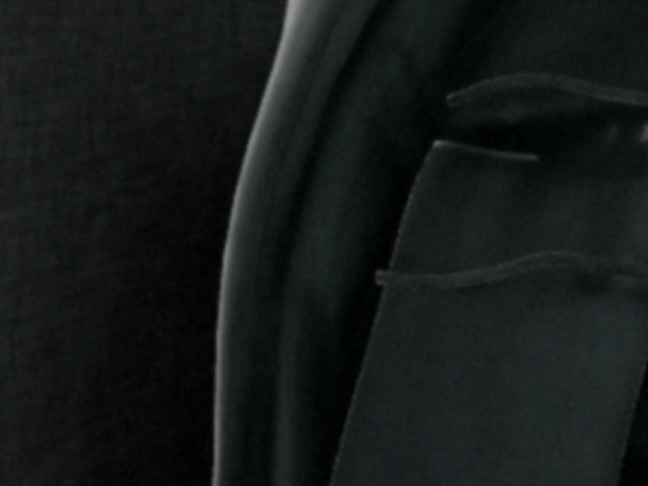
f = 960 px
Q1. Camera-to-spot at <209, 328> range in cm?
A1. roughly 35.6 centimeters

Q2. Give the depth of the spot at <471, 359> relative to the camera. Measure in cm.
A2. roughly 10.3 centimeters

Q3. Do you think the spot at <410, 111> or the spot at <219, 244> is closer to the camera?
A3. the spot at <410, 111>

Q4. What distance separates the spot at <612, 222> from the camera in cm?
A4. roughly 10.7 centimeters

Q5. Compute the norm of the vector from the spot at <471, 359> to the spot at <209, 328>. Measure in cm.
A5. roughly 26.0 centimeters

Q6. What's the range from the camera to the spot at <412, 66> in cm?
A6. roughly 12.6 centimeters

